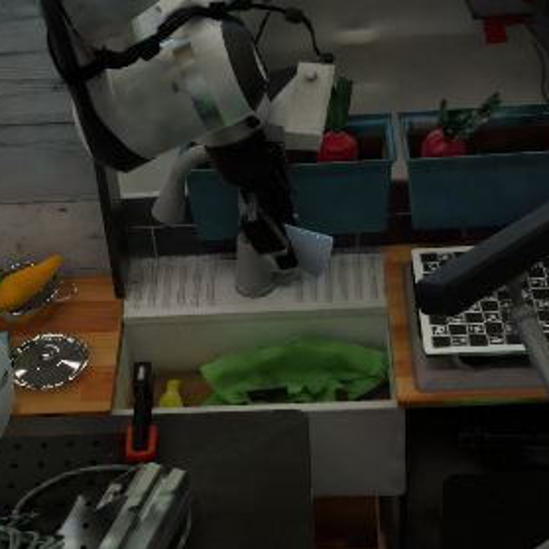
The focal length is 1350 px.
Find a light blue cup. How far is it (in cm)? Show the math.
Position in the image: (321, 246)
Endpoints: (299, 269), (309, 230)
Size in the image = sqrt((309 - 299)^2 + (269 - 230)^2) = 40 px
Physical size ≈ 4.4 cm
Distance from the camera = focal length * physical size / size in the image = 1350 * 4.4 / 40 = 148.5 cm
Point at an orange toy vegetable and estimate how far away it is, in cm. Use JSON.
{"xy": [36, 278], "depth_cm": 166.2}
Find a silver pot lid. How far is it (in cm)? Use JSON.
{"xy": [71, 357], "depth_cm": 160.5}
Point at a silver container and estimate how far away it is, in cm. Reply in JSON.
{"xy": [38, 309], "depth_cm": 164.6}
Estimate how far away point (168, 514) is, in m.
1.167
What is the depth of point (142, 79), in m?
1.222
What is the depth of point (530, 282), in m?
1.569
